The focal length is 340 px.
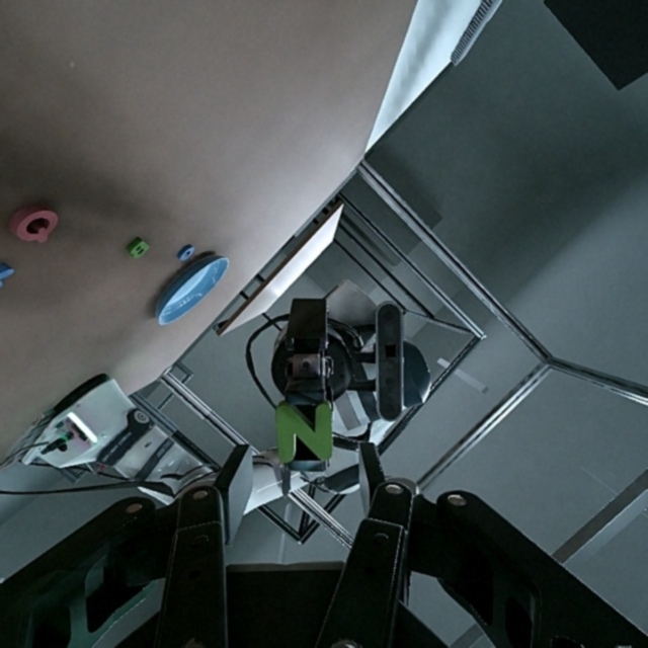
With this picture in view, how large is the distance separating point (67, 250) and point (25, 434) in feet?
1.664

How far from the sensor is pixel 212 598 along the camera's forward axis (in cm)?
6.5

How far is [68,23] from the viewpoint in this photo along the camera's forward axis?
0.196 m

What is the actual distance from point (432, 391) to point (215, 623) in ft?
6.810

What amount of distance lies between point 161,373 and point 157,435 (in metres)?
0.691

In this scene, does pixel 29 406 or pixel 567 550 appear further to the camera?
pixel 567 550

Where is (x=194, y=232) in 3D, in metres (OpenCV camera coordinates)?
(-0.217, -0.154, 0.567)

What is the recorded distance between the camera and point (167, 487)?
2.227 feet

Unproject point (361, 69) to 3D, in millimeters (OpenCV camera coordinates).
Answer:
(69, -460, 610)

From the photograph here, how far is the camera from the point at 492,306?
1377mm

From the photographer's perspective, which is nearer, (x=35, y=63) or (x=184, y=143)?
(x=35, y=63)

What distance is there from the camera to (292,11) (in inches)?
13.48

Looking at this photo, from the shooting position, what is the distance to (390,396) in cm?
33.2

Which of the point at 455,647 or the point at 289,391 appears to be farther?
the point at 455,647

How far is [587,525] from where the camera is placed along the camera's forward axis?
85.8 centimetres

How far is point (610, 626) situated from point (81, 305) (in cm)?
54.7

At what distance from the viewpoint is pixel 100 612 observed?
3.65 inches
